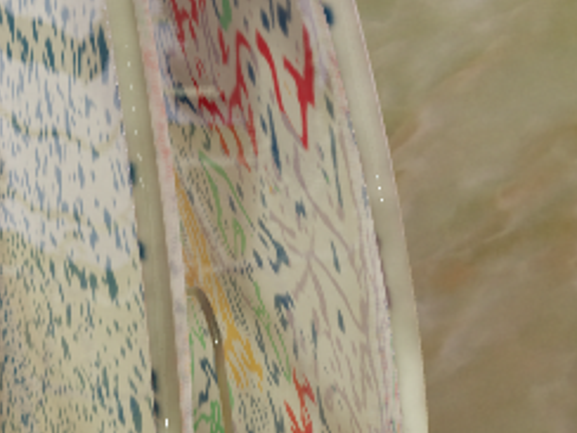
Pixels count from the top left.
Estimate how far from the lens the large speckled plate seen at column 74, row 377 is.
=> Around 20.0 centimeters.
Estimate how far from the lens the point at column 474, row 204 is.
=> Around 34.3 centimeters.
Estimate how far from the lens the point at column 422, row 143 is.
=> Around 36.9 centimeters.
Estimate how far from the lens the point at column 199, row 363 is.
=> Around 28.8 centimeters.
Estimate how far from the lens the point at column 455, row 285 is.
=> Around 32.4 centimeters.
